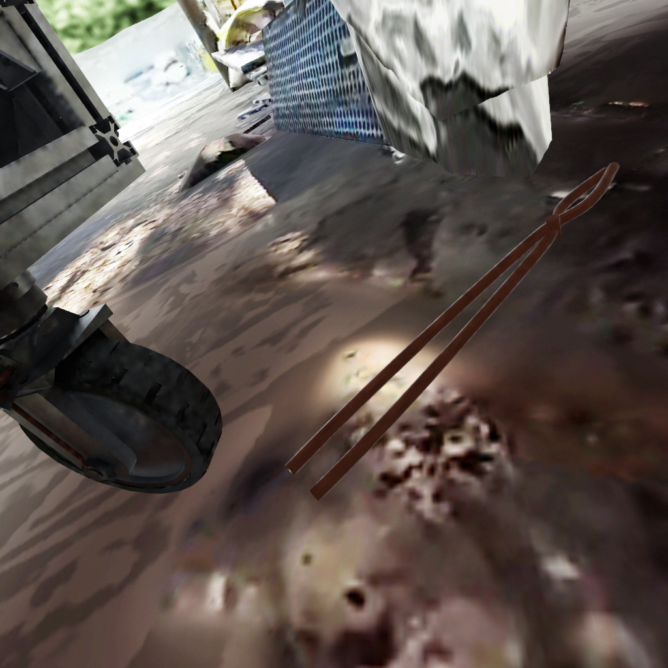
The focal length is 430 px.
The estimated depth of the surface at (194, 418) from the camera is 32 cm.
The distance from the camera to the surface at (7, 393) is 27 cm.
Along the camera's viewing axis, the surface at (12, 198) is 22 cm out.
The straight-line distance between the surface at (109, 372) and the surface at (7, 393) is 6 cm.
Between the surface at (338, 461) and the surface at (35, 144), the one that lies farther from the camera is the surface at (338, 461).
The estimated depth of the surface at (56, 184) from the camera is 24 cm.
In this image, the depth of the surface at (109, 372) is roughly 29 cm.
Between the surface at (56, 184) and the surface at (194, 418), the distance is 17 cm.
